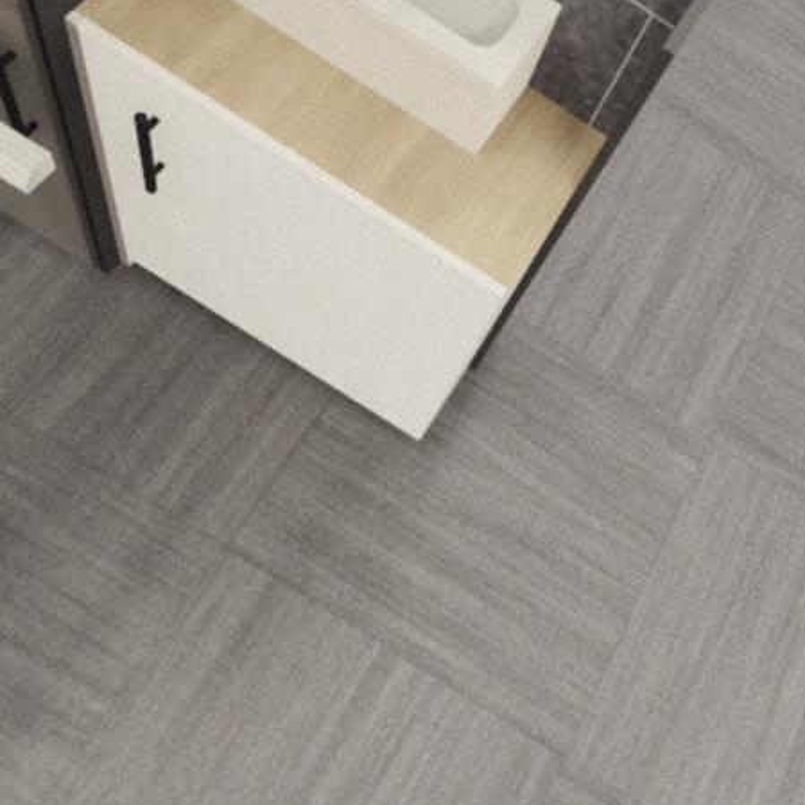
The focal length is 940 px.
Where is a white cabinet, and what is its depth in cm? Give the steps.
Pixel: (425, 307)
Endpoints: (100, 133), (462, 365)
Apparent size = sqrt((462 - 100)**2 + (365 - 133)**2) = 430 px
Physical size ~ 45.5 cm
Depth = focal length * physical size / apparent size = 940 * 45.5 / 430 = 99.5 cm
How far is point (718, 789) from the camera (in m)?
1.23
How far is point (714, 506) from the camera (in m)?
1.38
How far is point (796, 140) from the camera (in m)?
1.71
